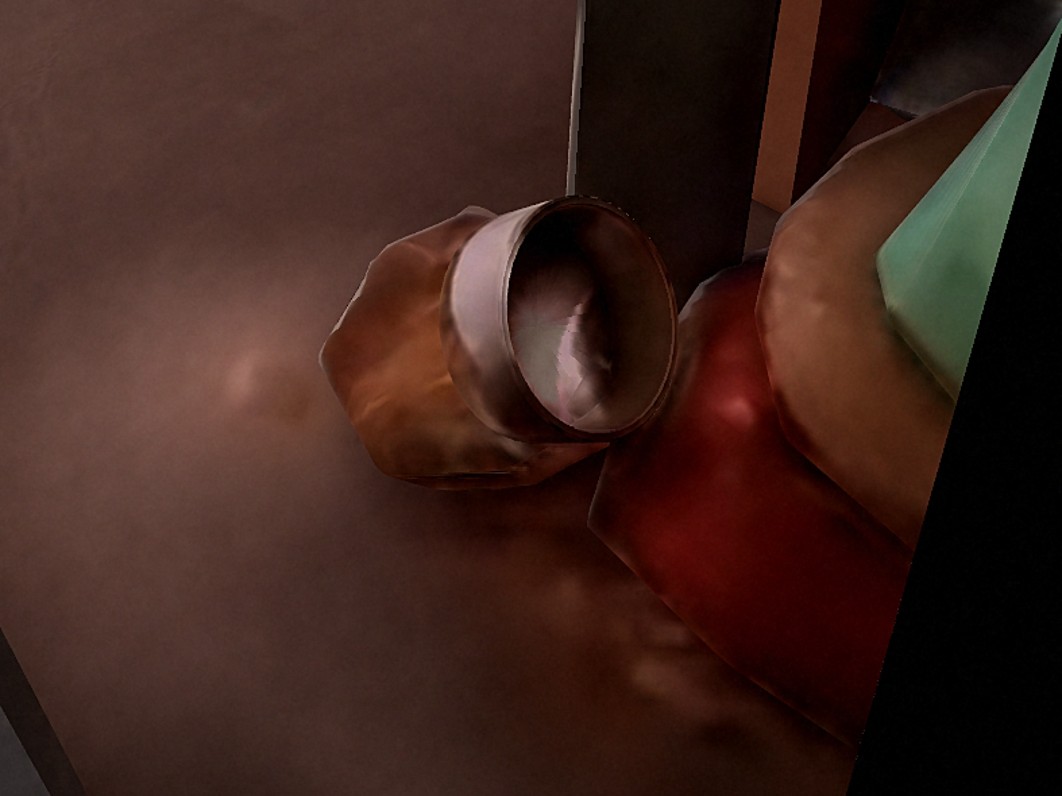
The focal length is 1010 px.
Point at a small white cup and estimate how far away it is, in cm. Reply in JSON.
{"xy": [509, 343], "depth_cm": 36.3}
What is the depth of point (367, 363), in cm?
45.3
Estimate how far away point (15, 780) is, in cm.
20.4
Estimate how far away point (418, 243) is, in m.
0.52
